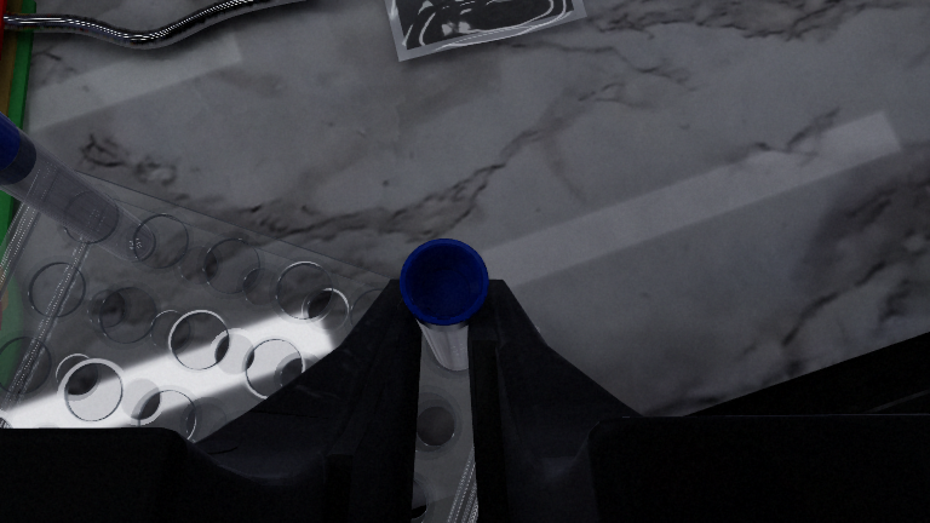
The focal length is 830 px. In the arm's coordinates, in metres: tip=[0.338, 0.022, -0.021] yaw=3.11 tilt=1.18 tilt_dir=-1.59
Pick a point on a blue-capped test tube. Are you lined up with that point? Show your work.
Blue-capped test tube: pixel (85, 211)
Where the gripper would land if lowered straight down: (465, 331)
Offset right in the image ≈ -0.085 m
Offset up in the image ≈ 0.022 m
Image right, in the arm's axes = (cos(yaw), sin(yaw)) = (cos(3.11), sin(3.11)) = (-1.000, 0.032)
Image up, in the arm's axes = (-sin(yaw), cos(yaw)) = (-0.032, -1.000)
Move = offset right × image right + offset up × image up = -0.085 × (-1.000, 0.032) + 0.022 × (-0.032, -1.000) = (0.084, -0.025) m
Goal = tip + move = (0.338, 0.022) + (0.084, -0.025) = (0.422, -0.003) m
Length of the move = √(0.084² + (-0.025)²) = 0.088 m
Lined up (within 0.02 m)? 0.088 ≥ 0.02, so no
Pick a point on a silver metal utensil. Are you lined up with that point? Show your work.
Silver metal utensil: pixel (171, 30)
Where the gripper would land if lowered straight down: (465, 331)
Offset right in the image ≈ -0.085 m
Offset up in the image ≈ 0.088 m
Image right, in the arm's axes = (cos(yaw), sin(yaw)) = (cos(3.11), sin(3.11)) = (-1.000, 0.032)
Image up, in the arm's axes = (-sin(yaw), cos(yaw)) = (-0.032, -1.000)
Move = offset right × image right + offset up × image up = -0.085 × (-1.000, 0.032) + 0.088 × (-0.032, -1.000) = (0.082, -0.091) m
Goal = tip + move = (0.338, 0.022) + (0.082, -0.091) = (0.420, -0.069) m
Length of the move = √(0.082² + (-0.091)²) = 0.122 m
Lined up (within 0.02 m)? 0.122 ≥ 0.02, so no
